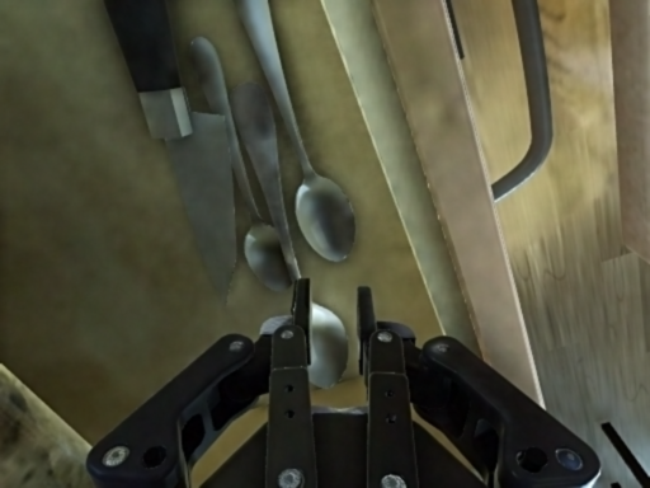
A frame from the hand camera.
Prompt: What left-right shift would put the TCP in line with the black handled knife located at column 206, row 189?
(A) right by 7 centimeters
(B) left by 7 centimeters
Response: (B)

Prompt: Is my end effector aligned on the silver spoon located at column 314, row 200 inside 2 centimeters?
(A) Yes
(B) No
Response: (B)

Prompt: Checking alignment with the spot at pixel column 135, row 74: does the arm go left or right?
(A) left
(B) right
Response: (A)

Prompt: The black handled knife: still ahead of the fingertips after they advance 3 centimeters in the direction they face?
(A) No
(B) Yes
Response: (B)

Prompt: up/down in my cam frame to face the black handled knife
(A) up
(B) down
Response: (A)

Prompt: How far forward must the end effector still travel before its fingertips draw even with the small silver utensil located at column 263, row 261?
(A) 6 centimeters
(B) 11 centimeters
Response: (A)

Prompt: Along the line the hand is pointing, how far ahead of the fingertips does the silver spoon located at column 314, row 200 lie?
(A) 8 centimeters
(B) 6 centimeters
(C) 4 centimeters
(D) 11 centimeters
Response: (B)

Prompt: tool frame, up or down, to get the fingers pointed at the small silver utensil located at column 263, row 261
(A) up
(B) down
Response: (B)

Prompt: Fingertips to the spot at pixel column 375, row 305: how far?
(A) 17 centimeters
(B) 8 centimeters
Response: (B)

